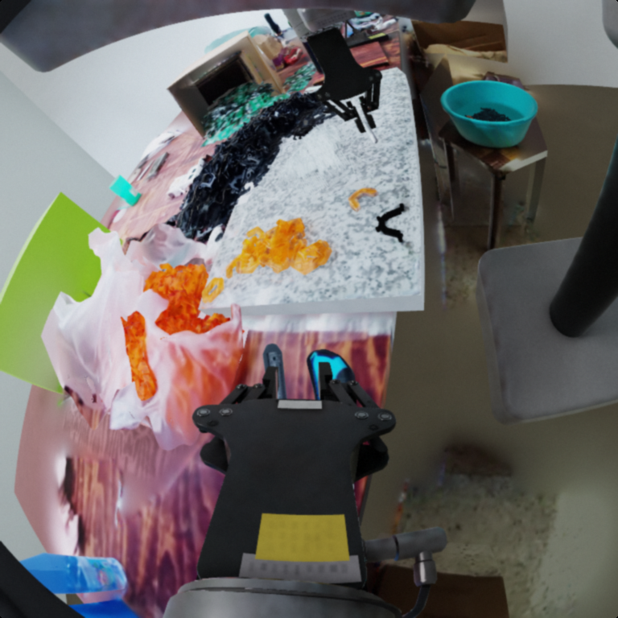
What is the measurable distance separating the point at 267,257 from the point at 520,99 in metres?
0.94

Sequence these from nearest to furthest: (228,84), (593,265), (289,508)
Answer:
(289,508)
(593,265)
(228,84)

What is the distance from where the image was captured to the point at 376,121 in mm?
431

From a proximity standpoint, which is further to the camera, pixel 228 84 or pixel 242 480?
pixel 228 84

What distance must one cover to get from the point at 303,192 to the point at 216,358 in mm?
263

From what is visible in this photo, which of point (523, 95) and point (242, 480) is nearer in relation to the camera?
point (242, 480)

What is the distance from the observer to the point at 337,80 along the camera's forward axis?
29.5 cm

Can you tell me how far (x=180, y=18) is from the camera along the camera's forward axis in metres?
0.01

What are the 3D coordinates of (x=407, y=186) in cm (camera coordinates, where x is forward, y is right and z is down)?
(33.9, 12.3, -15.3)

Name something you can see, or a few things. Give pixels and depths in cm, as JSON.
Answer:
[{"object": "speckled slab", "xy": [367, 278], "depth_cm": 30.9}, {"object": "teal basin", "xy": [517, 105], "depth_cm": 63.5}, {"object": "stool", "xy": [495, 162], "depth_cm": 65.3}]

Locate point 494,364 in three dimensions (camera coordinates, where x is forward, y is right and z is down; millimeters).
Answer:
(664, 478, 142)

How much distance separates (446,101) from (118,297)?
981 millimetres

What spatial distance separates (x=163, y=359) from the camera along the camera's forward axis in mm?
324

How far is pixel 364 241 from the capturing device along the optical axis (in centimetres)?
33.1

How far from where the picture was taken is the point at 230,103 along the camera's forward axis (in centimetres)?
78.5

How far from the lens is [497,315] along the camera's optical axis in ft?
2.16

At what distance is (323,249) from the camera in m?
0.34

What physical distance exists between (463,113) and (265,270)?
914mm
